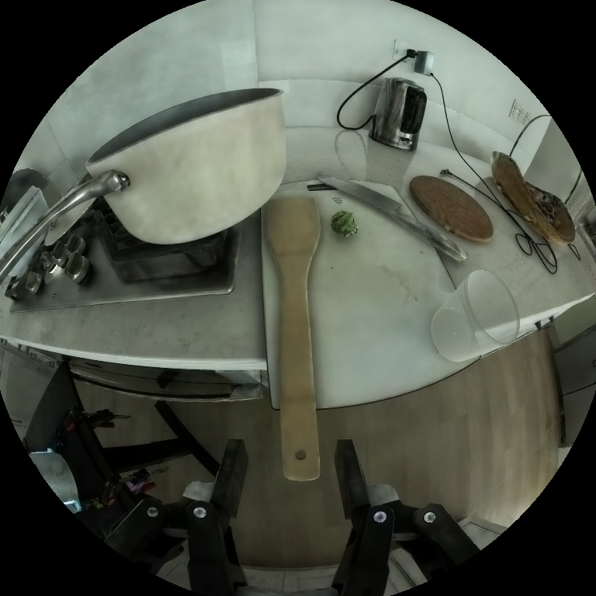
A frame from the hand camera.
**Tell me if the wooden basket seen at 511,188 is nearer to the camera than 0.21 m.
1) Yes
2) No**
2

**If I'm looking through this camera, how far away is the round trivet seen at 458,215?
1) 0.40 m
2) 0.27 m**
2

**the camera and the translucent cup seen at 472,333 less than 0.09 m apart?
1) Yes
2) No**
2

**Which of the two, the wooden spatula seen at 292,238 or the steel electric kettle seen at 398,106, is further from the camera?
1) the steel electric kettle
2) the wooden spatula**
1

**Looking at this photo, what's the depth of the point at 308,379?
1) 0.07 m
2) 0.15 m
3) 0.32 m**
2

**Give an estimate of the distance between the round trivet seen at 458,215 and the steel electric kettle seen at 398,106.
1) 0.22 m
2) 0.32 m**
2

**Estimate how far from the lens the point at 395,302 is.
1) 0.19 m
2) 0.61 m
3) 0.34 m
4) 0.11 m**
1

